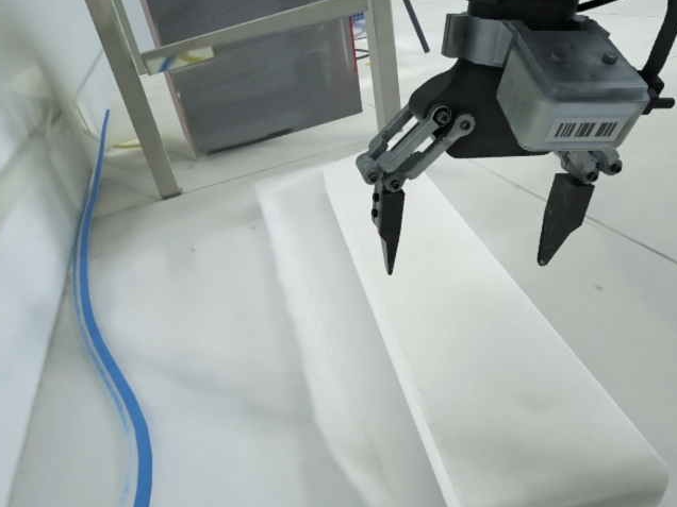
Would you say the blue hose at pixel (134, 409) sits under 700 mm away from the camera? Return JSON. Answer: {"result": true}
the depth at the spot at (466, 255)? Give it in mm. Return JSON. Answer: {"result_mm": 379}
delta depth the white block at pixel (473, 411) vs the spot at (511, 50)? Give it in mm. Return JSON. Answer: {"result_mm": 56}
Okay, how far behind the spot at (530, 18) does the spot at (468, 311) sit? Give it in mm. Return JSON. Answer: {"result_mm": 113}
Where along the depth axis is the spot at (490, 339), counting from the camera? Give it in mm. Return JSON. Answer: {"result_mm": 301}
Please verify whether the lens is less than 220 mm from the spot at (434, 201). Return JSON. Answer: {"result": false}
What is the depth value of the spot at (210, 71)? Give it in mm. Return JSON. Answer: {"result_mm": 716}
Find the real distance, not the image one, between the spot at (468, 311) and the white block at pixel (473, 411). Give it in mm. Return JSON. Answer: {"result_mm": 81}
